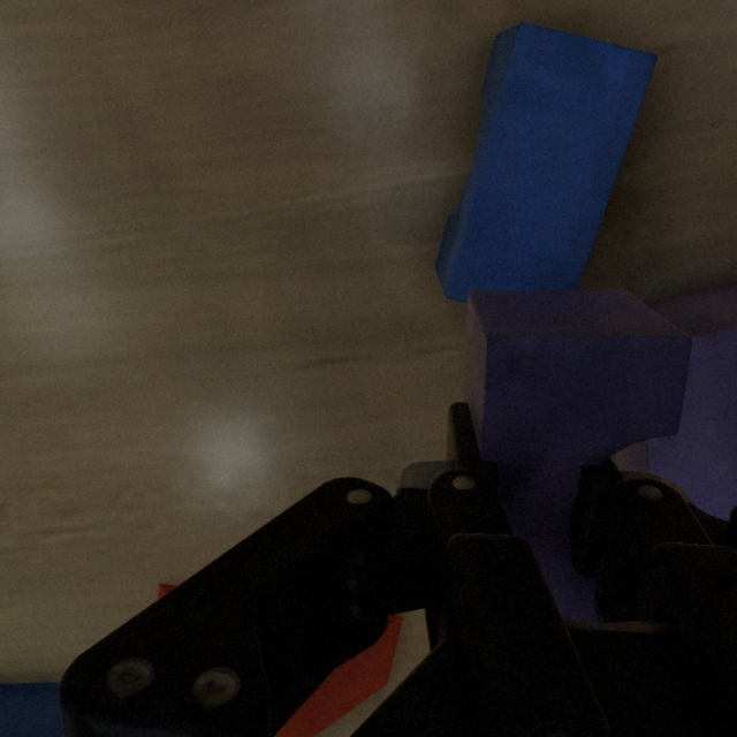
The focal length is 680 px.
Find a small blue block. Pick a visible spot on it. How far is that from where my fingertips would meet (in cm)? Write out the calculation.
Where the fingertips would meet: pixel (509, 443), depth ≈ 16.4 cm
Small blue block: pixel (547, 114), depth ≈ 18.1 cm
Forward = object depth − fingertip depth = 18.1 − 16.4 = 1.7 cm
Right of the fingertips ≈ 1.4 cm
Down from the fingertips ≈ -8.6 cm
Distance = √(forward² + right² + down²) = √(1.7² + 1.4² + (-8.6)²) = 8.9 cm
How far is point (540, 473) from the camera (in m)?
0.133
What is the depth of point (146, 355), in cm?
24.8
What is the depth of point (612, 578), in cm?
12.1
